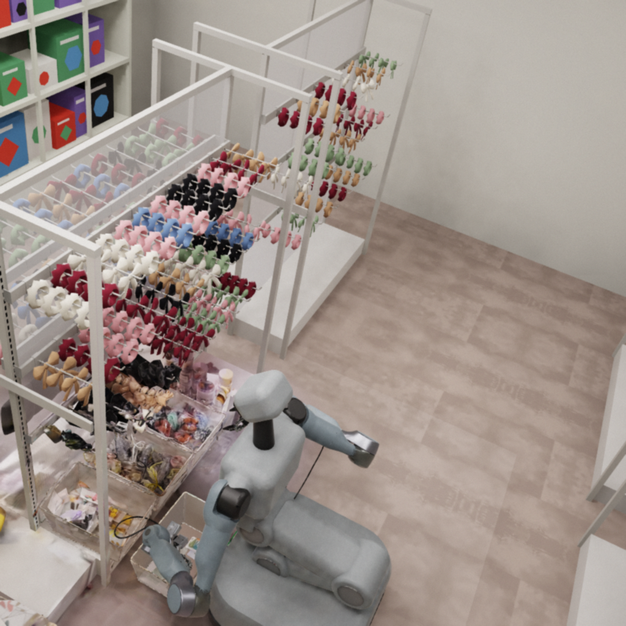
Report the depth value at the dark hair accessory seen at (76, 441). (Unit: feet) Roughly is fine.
The camera's distance to the dark hair accessory seen at (76, 441) comes out to 8 ft.
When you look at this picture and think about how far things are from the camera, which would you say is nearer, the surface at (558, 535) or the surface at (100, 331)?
When the surface at (558, 535) and the surface at (100, 331) are compared by distance to the camera, the closer is the surface at (100, 331).
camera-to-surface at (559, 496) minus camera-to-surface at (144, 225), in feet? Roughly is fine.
The extra depth of the surface at (559, 496) over the surface at (144, 225) is 3 ft.
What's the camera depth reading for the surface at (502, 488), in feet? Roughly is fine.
The camera is separated from the surface at (502, 488) by 11 ft.
